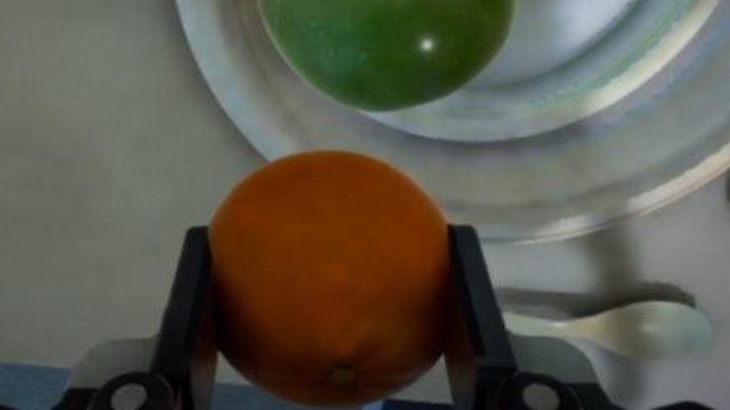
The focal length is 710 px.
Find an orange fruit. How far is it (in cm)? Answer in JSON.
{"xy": [307, 297], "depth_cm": 11.9}
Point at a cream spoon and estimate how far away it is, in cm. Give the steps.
Position in the image: (683, 323)
Edge pixels: (522, 331), (711, 331)
Size in pixels = 711 - 522 = 189 px
Physical size ≈ 8.3 cm
Distance = focal length · physical size / size in pixels = 710 · 8.3 / 189 = 31.2 cm
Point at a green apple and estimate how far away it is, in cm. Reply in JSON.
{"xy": [382, 25], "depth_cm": 17.1}
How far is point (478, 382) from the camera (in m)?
0.11
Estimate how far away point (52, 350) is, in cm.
32.9
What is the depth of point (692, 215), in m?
0.29
